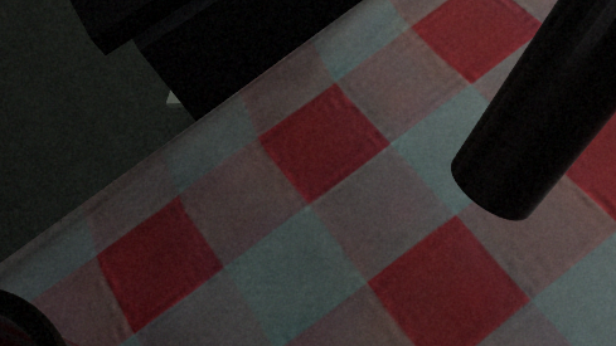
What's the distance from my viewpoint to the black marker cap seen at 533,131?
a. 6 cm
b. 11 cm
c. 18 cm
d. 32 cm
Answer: b.
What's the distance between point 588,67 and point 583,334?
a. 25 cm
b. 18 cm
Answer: b.
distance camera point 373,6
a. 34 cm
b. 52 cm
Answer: a.
